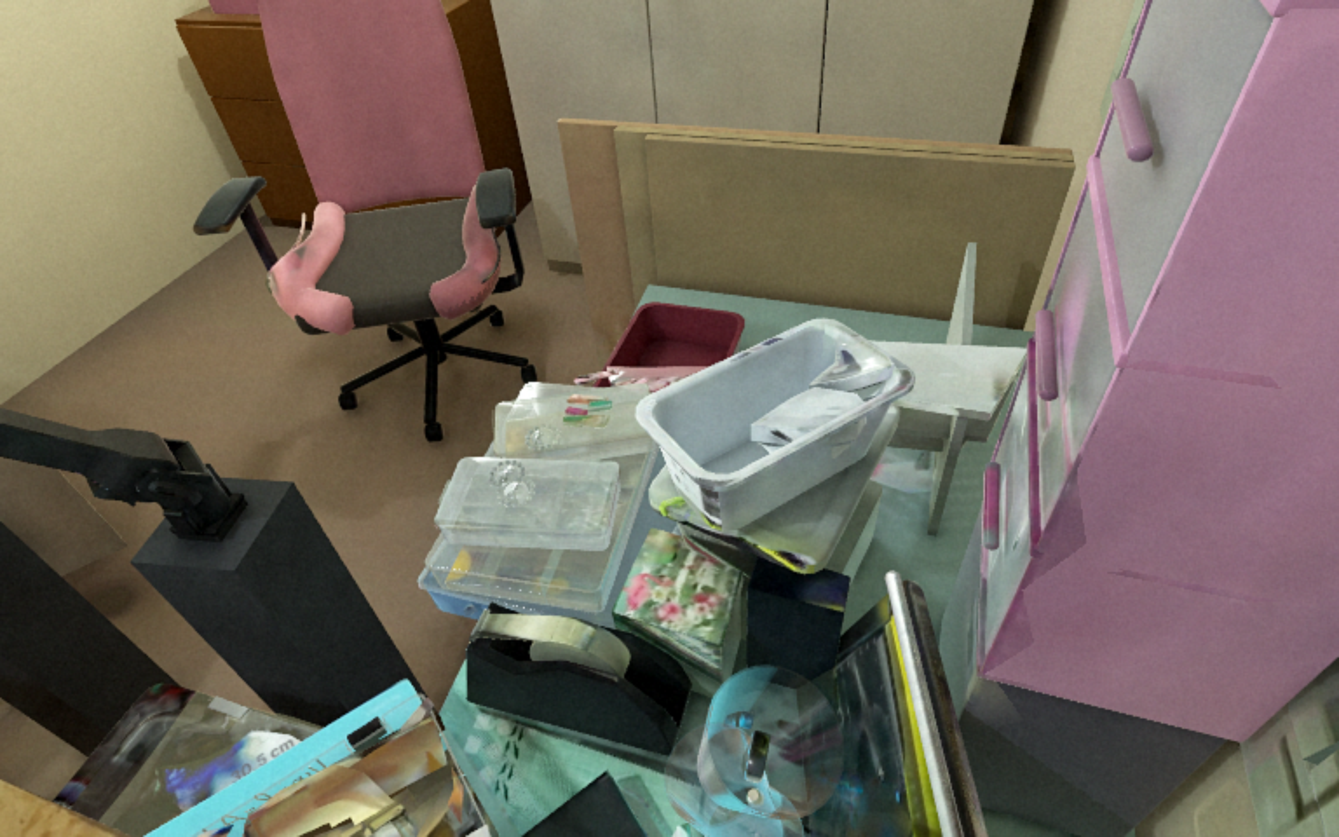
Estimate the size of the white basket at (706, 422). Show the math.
Real span ≈ 20.9 cm
Edge pixels: (671, 475), (886, 352)
Span in pixels = √((886 - 671)² + (475 - 352)²) = 248 px
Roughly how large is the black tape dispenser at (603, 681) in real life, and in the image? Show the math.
Real span ≈ 20.7 cm
Edge pixels: (467, 645), (686, 704)
Span in pixels = √((686 - 467)² + (704 - 645)²) = 227 px
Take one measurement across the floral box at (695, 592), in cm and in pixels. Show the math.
Real span ≈ 9.3 cm
Edge pixels: (662, 650), (714, 561)
Span in pixels = √((714 - 662)² + (650 - 561)²) = 103 px
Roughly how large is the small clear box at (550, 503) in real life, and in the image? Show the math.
Real span ≈ 17.6 cm
Edge pixels: (439, 500), (617, 505)
Span in pixels = √((617 - 439)² + (505 - 500)²) = 178 px
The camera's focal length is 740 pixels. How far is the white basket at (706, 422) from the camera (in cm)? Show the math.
Distance from the camera = focal length × real span / span in pixels = 740 × 20.9 / 248 = 62.4 cm
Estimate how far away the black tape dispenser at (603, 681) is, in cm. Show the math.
Distance from the camera = focal length × real span / span in pixels = 740 × 20.7 / 227 = 67.5 cm
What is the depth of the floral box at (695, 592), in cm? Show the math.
Distance from the camera = focal length × real span / span in pixels = 740 × 9.3 / 103 = 66.8 cm
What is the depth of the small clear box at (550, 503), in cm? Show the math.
Distance from the camera = focal length × real span / span in pixels = 740 × 17.6 / 178 = 73.2 cm
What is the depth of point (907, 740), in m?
0.54
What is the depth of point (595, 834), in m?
0.61
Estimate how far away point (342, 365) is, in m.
2.36
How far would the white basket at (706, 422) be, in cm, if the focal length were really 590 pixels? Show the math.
Distance from the camera = focal length × real span / span in pixels = 590 × 20.9 / 248 = 49.7 cm
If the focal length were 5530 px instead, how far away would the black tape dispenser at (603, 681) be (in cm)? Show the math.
Distance from the camera = focal length × real span / span in pixels = 5530 × 20.7 / 227 = 504.3 cm
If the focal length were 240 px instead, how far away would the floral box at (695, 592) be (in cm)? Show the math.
Distance from the camera = focal length × real span / span in pixels = 240 × 9.3 / 103 = 21.7 cm
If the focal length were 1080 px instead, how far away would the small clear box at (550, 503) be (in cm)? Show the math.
Distance from the camera = focal length × real span / span in pixels = 1080 × 17.6 / 178 = 106.8 cm
